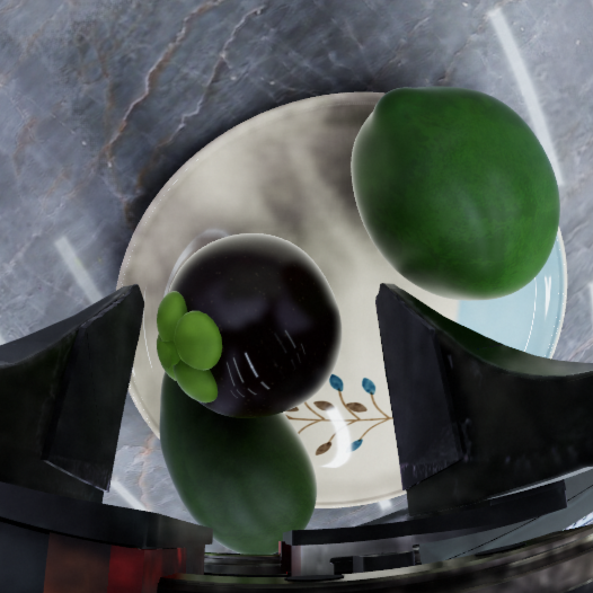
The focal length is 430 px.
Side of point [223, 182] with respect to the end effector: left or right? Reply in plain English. Relative to the end effector, point [223, 182] falls on the left.
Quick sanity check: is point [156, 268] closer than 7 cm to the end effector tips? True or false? true
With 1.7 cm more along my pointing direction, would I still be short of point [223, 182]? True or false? true
